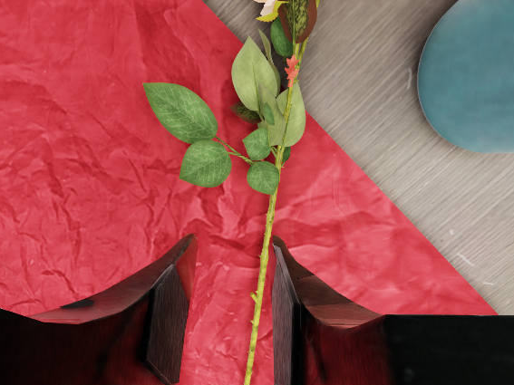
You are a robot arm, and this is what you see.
Aligning the TCP with the point at (401,75) requires a shift to the right.
The left-right offset of the point at (483,4) with respect to the end effector is 12.1 cm right.
